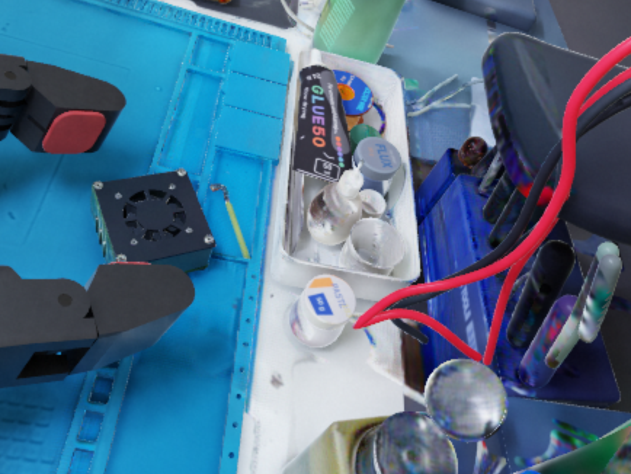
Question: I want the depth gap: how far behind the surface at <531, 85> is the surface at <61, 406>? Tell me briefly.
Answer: The surface at <61, 406> is more remote from the camera than the surface at <531, 85> by 62mm.

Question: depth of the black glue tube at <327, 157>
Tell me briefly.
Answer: The range from the camera to the black glue tube at <327, 157> is 441mm.

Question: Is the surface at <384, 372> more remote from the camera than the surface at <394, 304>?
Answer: yes

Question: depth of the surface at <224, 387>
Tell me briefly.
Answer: The surface at <224, 387> is at a depth of 366mm.

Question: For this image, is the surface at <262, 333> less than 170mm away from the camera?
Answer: no

